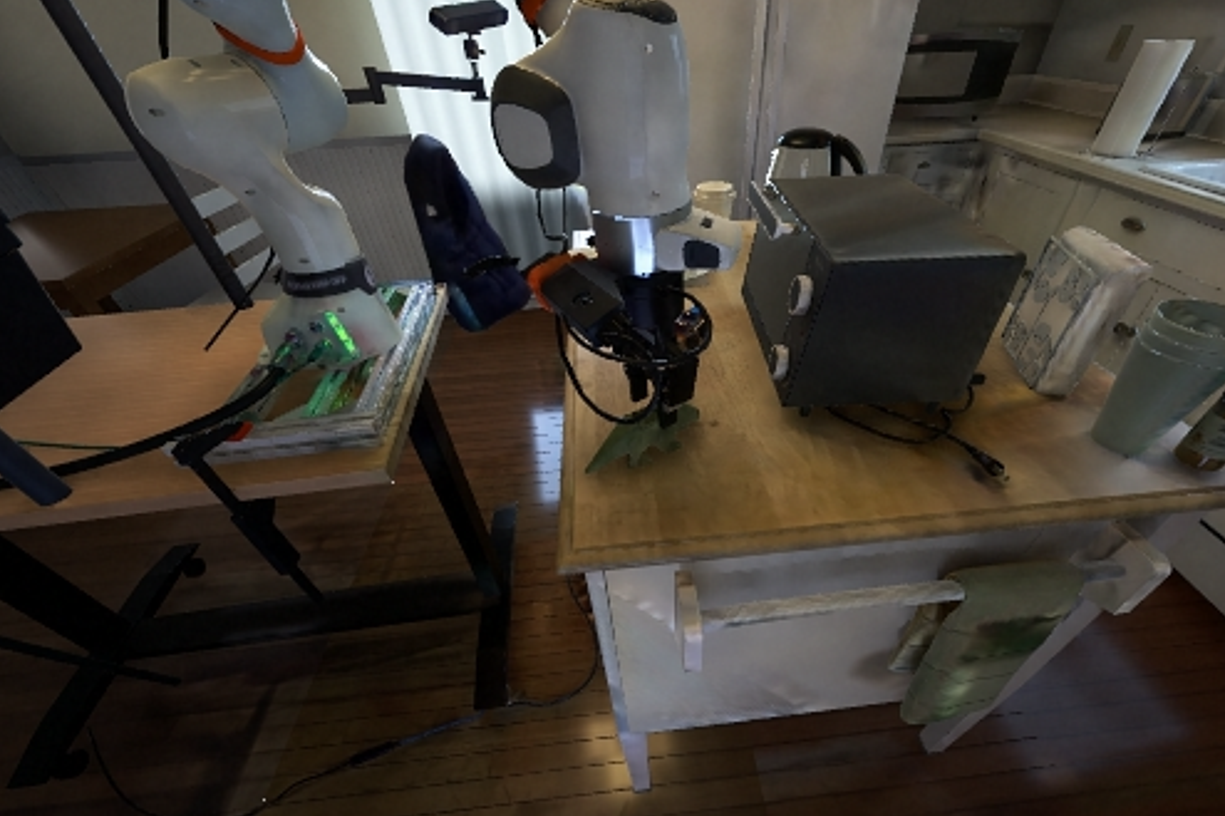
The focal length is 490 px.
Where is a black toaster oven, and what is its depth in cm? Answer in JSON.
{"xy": [886, 276], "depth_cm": 52.0}
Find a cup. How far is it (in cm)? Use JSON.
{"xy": [1129, 405], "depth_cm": 54.8}
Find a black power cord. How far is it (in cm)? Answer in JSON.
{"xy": [988, 465], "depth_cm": 54.7}
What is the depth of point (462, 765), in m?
1.177
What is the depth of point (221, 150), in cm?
58.3
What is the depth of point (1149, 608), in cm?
141.3
